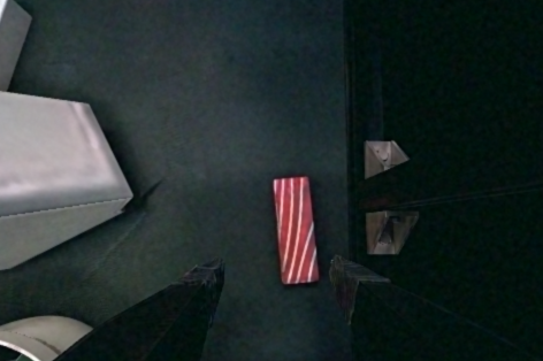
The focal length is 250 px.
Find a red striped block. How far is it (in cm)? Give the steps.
Position in the image: (296, 199)
Opposite edges: (291, 178), (300, 282)
Apparent size = sqrt((300 - 291)^2 + (282 - 178)^2) = 104 px
Real size ≈ 7.5 cm
Depth = focal length * real size / apparent size = 250 * 7.5 / 104 = 18.0 cm
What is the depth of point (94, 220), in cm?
17.3
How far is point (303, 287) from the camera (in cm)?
18.9
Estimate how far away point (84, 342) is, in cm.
6.0
